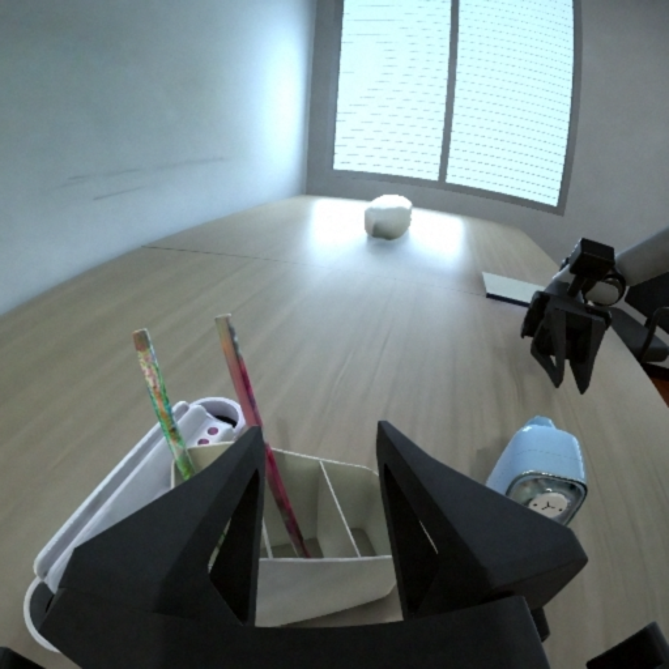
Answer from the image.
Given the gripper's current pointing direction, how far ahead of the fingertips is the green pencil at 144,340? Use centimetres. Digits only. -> 3
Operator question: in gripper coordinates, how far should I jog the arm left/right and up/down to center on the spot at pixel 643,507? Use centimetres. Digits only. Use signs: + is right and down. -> +32, +17
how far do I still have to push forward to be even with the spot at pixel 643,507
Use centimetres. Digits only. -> 2
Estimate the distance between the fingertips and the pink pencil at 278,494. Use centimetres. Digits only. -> 7
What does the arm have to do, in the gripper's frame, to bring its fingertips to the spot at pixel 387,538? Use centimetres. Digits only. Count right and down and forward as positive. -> +4, +12, +3
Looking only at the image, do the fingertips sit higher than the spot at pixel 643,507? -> yes
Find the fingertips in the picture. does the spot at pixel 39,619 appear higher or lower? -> lower
